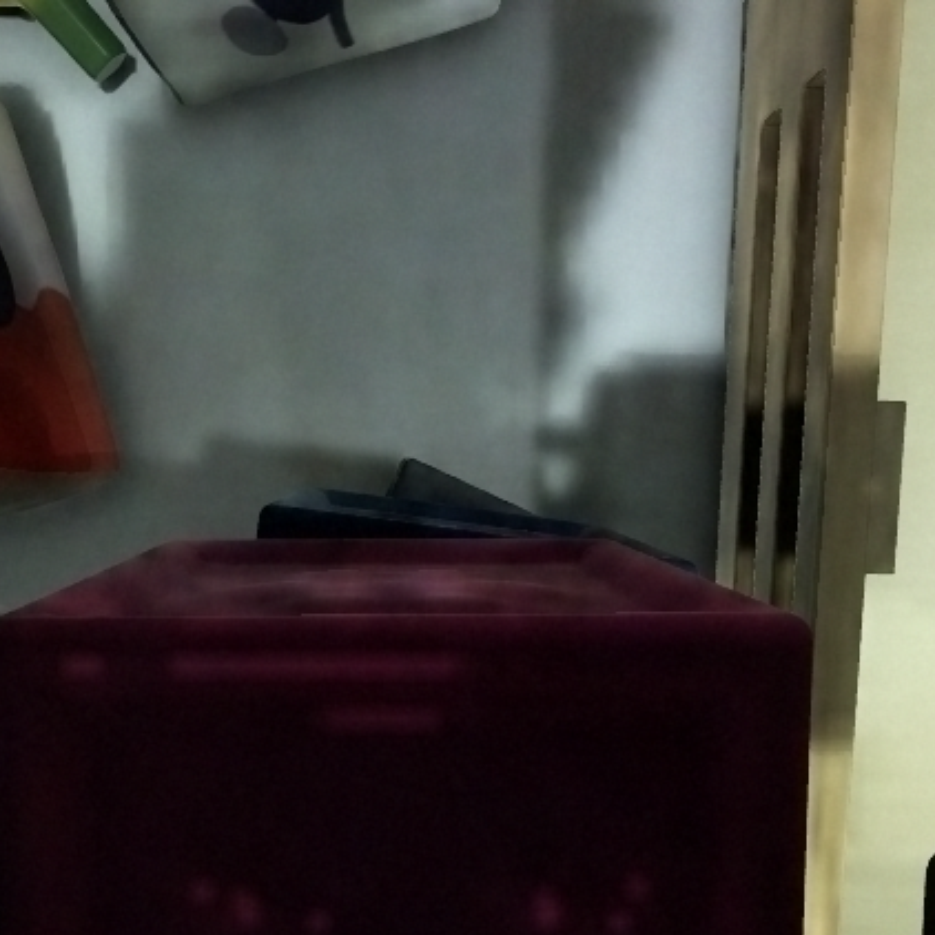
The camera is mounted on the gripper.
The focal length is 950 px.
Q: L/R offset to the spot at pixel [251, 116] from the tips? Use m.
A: left 0.033 meters
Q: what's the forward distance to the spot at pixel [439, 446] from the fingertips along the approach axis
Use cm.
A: about 15.1 centimeters
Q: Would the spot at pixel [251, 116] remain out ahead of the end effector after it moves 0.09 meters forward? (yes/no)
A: yes
